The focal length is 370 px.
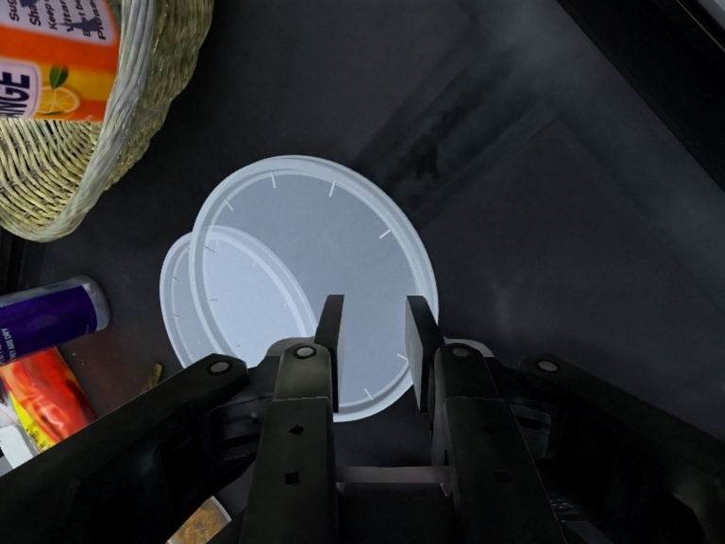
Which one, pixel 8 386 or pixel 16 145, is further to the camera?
pixel 8 386

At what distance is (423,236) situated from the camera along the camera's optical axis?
0.446 feet

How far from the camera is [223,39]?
15.7 centimetres

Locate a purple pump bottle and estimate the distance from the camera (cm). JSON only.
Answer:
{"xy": [69, 302], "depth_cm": 26.3}

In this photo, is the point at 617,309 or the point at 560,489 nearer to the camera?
the point at 560,489

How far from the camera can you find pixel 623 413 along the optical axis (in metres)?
0.068

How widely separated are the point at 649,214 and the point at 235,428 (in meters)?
0.119

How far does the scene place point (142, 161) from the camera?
0.695 feet

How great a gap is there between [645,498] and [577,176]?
0.080 metres

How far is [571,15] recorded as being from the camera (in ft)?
0.315

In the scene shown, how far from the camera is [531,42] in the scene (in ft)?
0.337

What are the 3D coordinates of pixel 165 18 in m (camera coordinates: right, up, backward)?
(-0.062, 0.080, -0.116)

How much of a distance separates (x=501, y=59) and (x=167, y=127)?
166mm

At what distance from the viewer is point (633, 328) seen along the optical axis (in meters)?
0.110

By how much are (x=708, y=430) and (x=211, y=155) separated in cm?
21.6

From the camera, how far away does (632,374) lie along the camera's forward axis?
11.3cm

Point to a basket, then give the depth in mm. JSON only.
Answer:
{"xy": [180, 27], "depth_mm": 126}

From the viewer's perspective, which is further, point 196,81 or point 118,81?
point 196,81

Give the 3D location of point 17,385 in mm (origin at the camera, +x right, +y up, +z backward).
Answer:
(-326, -107, -347)
